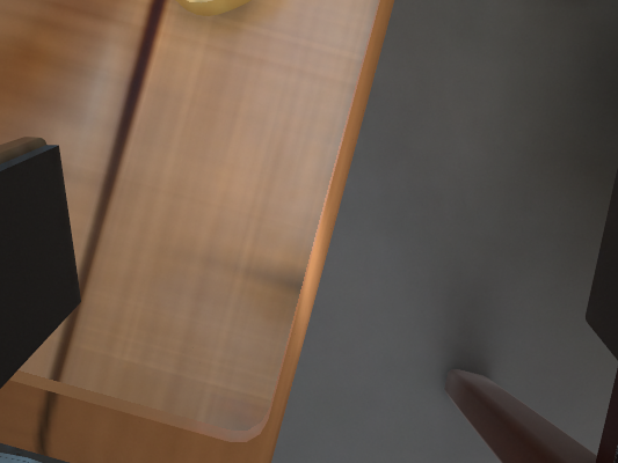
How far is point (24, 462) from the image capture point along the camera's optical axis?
1.466 ft

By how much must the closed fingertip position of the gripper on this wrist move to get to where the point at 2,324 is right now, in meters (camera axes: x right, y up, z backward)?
(-0.046, -0.012, 0.017)

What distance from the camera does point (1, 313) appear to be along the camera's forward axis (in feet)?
0.254

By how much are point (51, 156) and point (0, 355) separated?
1.21 inches

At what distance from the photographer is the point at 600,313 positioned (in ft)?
0.299

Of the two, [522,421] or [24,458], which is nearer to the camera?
[24,458]

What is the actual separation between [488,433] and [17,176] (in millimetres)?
581

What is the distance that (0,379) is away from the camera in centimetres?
7.8

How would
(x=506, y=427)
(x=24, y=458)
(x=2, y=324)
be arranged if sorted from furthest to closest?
(x=506, y=427)
(x=24, y=458)
(x=2, y=324)

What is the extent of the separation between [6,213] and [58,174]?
1.5 cm

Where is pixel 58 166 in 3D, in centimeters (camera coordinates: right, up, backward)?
(-4.0, 1.0, -9.1)

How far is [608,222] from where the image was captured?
0.294 feet

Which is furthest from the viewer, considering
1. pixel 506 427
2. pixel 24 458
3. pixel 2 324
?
pixel 506 427

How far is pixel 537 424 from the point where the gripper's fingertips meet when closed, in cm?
53.0

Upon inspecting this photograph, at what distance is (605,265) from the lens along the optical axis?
90 millimetres

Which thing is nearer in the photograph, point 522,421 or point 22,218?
point 22,218

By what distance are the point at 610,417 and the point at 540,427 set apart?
0.323 ft

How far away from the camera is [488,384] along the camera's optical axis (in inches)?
27.56

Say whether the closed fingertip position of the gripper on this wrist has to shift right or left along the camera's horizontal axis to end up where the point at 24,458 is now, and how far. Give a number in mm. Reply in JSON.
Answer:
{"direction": "left", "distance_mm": 225}

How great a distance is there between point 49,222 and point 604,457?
1.562ft

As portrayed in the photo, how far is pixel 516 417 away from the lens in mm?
549

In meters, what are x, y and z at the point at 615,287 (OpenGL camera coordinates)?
(0.048, -0.009, -0.087)

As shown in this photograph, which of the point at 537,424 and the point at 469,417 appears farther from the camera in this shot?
the point at 469,417

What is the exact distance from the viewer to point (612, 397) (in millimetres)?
444

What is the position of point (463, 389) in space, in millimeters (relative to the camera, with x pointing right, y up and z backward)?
(190, -195, -686)

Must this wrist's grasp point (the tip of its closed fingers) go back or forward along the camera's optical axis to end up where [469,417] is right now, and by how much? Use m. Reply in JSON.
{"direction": "forward", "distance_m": 0.547}
